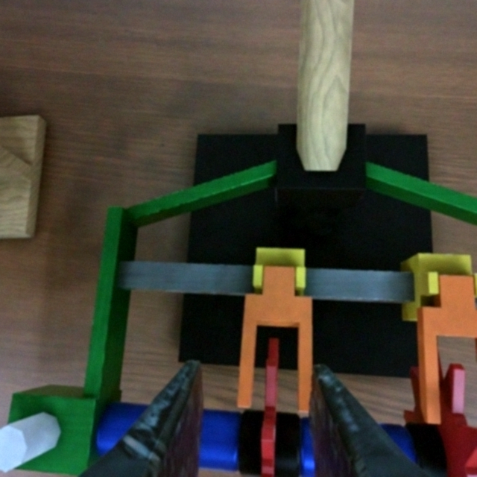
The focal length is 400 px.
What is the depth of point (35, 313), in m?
0.317
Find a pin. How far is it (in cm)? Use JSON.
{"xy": [13, 435], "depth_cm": 13.9}
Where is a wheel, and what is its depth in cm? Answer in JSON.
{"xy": [262, 443], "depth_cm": 12.8}
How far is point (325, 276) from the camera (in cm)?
16.9
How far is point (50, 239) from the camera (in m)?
0.329
